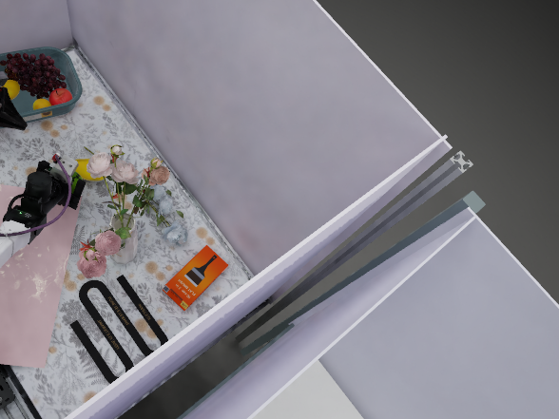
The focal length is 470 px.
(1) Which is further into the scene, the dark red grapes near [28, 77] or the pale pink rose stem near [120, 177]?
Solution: dark red grapes
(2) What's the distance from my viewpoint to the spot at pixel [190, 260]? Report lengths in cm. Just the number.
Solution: 148
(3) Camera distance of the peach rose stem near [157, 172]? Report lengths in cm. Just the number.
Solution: 111
